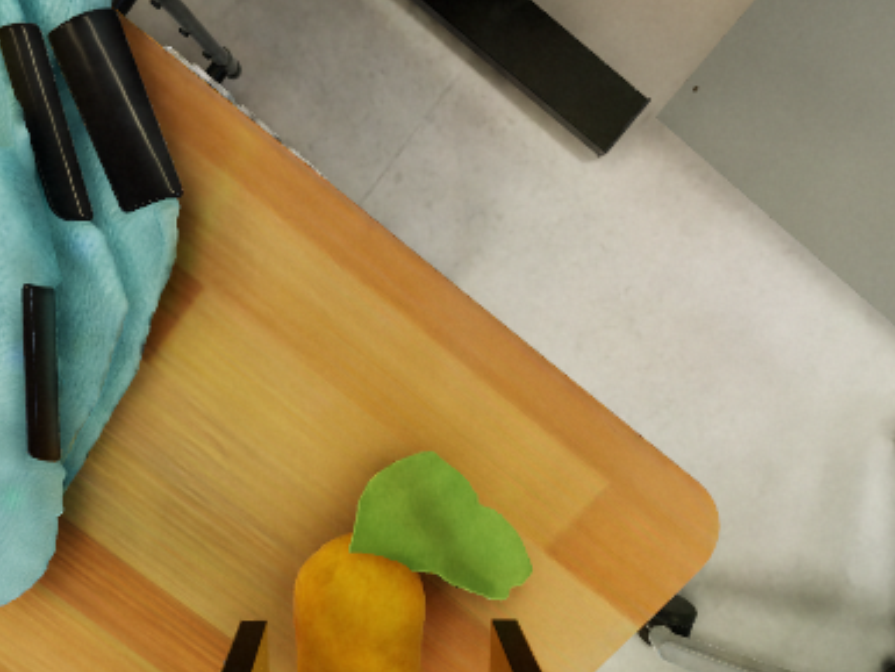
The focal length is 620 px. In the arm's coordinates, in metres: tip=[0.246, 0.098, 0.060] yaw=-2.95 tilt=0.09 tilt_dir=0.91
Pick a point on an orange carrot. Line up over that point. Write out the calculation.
Orange carrot: at (435, 524)
Going straight down, the gripper lands at: (381, 592)
Gap right in the picture ~ 0.017 m
Gap up in the picture ~ 0.027 m
Picture right, in the arm's axes = (cos(yaw), sin(yaw)) = (cos(-2.95), sin(-2.95)) = (-0.982, -0.190)
Picture up, in the arm's axes = (-sin(yaw), cos(yaw)) = (0.190, -0.982)
Move = gap right * picture right + gap up * picture up = 0.017 * (-0.982, -0.190) + 0.027 * (0.190, -0.982) = (-0.012, -0.030) m
Target = tip + move = (0.246, 0.098) + (-0.012, -0.030) = (0.234, 0.068) m
Distance to move = sqrt((-0.012)**2 + (-0.030)**2) = 0.032 m
Lined up before moving (within 0.02 m)? 0.032 >= 0.02, so no
